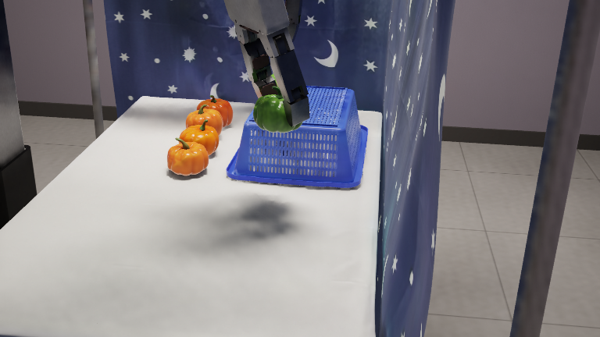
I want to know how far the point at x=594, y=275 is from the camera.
2.45 m
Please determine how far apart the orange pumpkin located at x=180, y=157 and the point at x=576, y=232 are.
1.96 m
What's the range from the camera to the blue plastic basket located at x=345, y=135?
1.31 m
